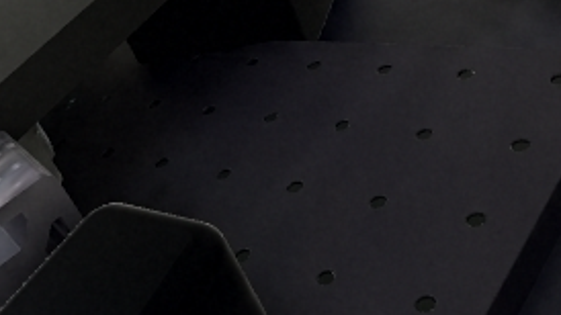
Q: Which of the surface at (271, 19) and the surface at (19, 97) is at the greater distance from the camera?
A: The surface at (271, 19)
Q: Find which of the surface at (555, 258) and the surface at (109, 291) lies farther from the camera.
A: The surface at (555, 258)
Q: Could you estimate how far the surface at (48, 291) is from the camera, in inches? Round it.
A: 7 in
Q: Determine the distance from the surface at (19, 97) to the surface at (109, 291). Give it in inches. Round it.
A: 3 in
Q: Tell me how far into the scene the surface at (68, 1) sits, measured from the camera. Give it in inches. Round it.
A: 9 in
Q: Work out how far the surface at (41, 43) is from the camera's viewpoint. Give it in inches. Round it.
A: 9 in
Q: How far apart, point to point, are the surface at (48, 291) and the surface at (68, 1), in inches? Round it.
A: 4 in
